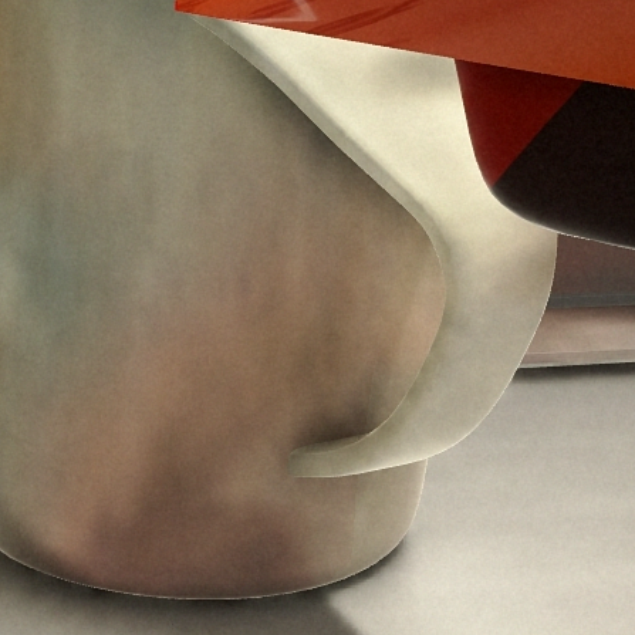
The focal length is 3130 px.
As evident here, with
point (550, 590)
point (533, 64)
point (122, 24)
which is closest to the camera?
point (533, 64)

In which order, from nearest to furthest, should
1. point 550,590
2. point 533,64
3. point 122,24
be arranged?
point 533,64 < point 122,24 < point 550,590

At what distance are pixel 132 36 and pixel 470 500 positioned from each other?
0.12 meters

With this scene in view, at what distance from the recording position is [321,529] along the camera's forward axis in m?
0.50

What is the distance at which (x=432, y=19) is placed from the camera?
0.30 m

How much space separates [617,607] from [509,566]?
0.071 ft

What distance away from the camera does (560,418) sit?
1.904 ft

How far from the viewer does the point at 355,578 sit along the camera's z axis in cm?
51.3

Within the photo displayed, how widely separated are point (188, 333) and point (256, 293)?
12 mm

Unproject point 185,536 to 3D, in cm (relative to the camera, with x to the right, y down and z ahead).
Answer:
(-2.1, 3.4, 49.4)

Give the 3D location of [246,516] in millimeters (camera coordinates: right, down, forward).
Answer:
(-11, 31, 493)

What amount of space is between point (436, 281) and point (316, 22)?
19.5 centimetres

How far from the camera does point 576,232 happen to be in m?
0.31

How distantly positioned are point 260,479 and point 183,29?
2.94 inches

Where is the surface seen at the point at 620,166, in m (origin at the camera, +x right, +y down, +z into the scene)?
(0.029, -0.015, 0.301)

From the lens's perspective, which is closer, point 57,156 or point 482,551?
point 57,156

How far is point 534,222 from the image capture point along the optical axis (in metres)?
0.31

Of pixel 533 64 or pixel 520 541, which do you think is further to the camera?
pixel 520 541

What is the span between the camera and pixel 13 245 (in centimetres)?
49.3

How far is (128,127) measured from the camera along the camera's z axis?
1.543ft

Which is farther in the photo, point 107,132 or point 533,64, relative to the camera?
point 107,132

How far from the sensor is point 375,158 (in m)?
0.45

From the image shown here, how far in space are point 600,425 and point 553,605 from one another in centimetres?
7.7
